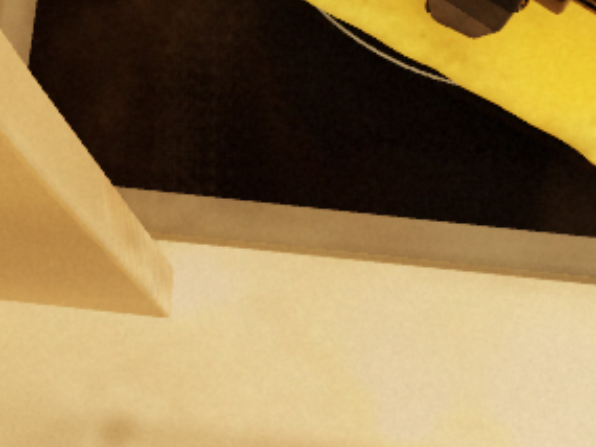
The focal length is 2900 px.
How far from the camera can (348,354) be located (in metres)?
0.515

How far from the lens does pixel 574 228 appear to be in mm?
512

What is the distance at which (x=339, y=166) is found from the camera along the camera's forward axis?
515 millimetres

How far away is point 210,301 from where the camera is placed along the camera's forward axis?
0.517 m

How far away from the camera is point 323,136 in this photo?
51.6 centimetres

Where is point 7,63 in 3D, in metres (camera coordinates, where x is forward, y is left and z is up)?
(0.295, 0.030, 0.016)

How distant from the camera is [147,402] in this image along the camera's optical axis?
515 mm

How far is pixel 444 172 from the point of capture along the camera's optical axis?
514 mm

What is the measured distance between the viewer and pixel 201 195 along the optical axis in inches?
20.27

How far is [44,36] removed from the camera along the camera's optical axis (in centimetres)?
51.9
